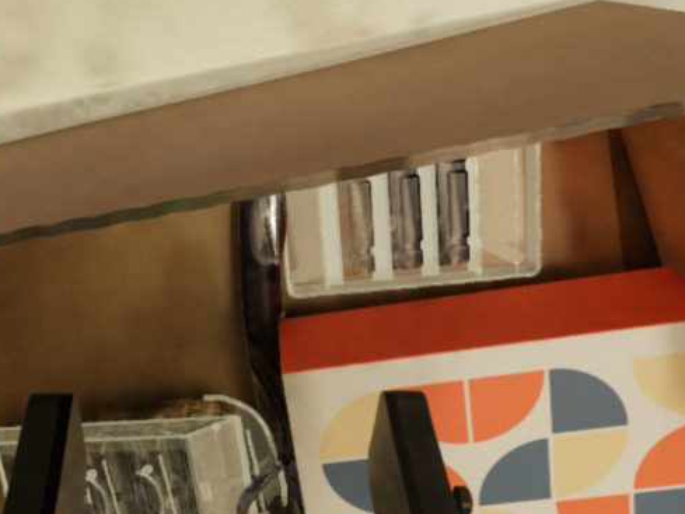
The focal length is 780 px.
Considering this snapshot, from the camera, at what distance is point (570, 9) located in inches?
8.45

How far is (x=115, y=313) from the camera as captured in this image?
235 mm

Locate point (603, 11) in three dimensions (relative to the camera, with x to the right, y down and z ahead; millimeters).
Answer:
(62, -60, 203)

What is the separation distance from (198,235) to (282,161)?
0.105 metres

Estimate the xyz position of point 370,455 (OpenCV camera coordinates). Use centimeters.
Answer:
(0.4, 3.3, 13.5)

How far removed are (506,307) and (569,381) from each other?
0.025m

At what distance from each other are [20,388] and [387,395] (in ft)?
0.526

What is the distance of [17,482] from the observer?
0.104m

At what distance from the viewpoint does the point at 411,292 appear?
24.4 cm

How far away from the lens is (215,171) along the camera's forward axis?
13.4cm

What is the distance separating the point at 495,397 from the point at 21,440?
0.425ft

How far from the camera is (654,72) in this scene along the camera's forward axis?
0.473ft

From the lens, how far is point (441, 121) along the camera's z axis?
0.139m

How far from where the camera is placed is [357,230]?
228 millimetres

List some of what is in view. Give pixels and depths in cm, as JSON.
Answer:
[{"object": "clear razor cartridge pack", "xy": [182, 462], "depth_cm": 23.4}]
